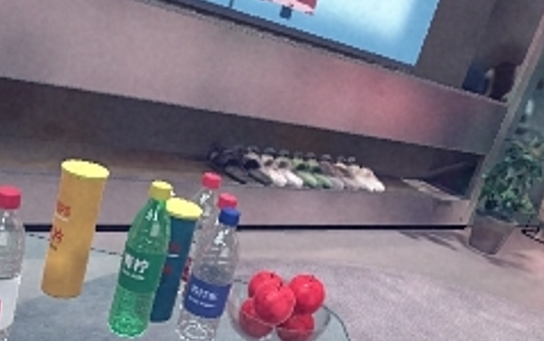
Q1. Report the depth value at the yellow lidded chip can at (64, 258). I need it in meters. Number only.
A1. 0.92

Q2. Determine whether the green soda bottle at (133, 317) is positioned at a distance of less than 2 m from the camera.
A2. Yes

Q3. Please report the distance between the lens and the red capped water bottle at (1, 269). I need it in meters. Number only.
A3. 0.74

Q4. how far away is the red fruit at (272, 301) from the camera in this shot
I need it in meters. Number only.
A4. 0.90

Q5. Could you estimate how far the clear fruit bowl at (267, 339) is from the camera in meters? Number only.
A5. 0.92

